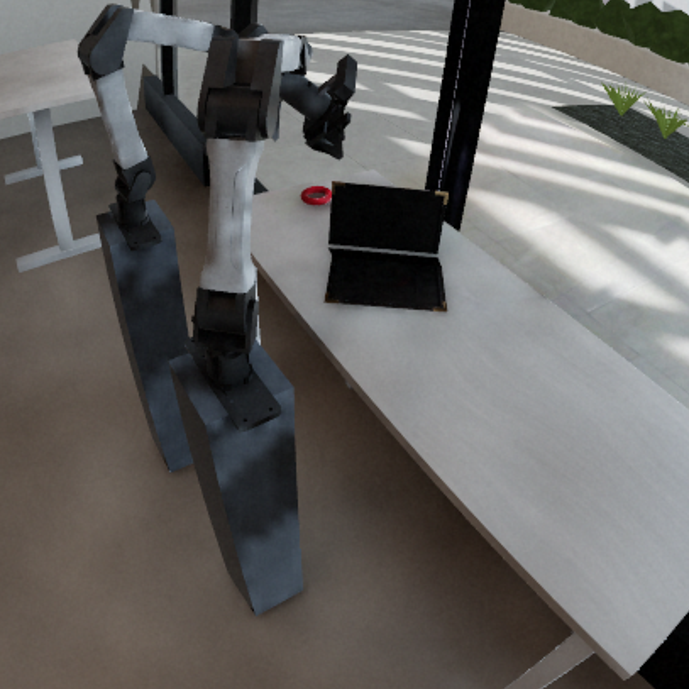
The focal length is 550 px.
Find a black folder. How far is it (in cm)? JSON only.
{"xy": [371, 207], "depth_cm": 106.1}
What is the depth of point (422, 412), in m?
0.81
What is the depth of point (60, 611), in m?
1.01
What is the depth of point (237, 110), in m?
0.62
